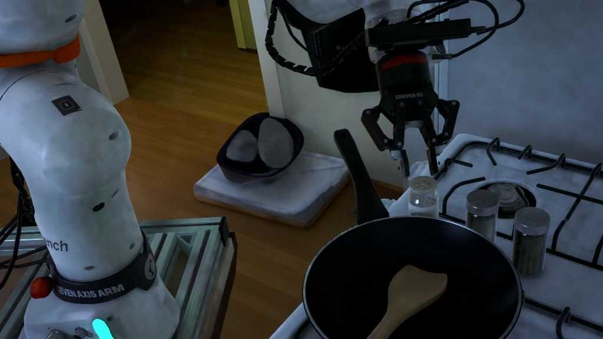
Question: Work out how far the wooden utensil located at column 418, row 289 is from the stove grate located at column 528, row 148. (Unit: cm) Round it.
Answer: 41 centimeters.

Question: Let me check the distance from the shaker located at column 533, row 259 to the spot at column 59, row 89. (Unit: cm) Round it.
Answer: 63 centimeters.

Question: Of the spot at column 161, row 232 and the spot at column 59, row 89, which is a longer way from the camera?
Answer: The spot at column 161, row 232.

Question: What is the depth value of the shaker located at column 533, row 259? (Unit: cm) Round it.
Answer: 84 centimeters.

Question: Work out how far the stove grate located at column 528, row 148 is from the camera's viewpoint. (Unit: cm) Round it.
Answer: 107 centimeters.

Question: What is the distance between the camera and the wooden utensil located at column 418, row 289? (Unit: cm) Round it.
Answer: 80 centimeters.

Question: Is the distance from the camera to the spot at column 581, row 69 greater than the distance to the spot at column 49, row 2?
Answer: Yes.

